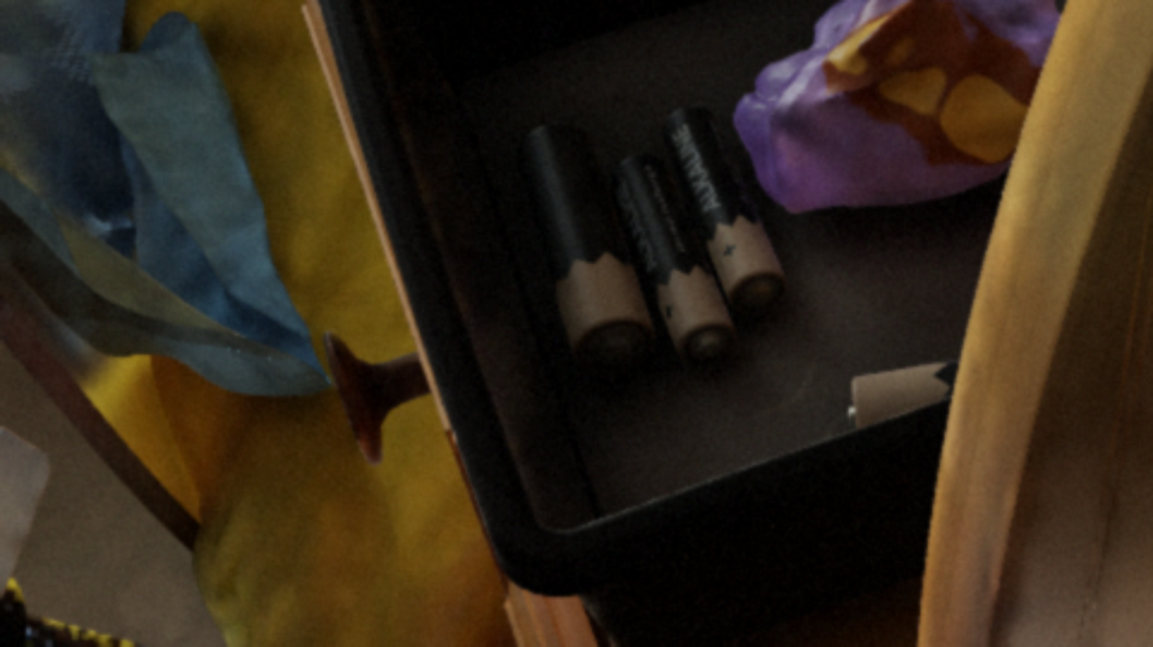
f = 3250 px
Any idea how wide the battery at pixel column 681, row 132 is in centimetres? Number only. Answer: 1.0
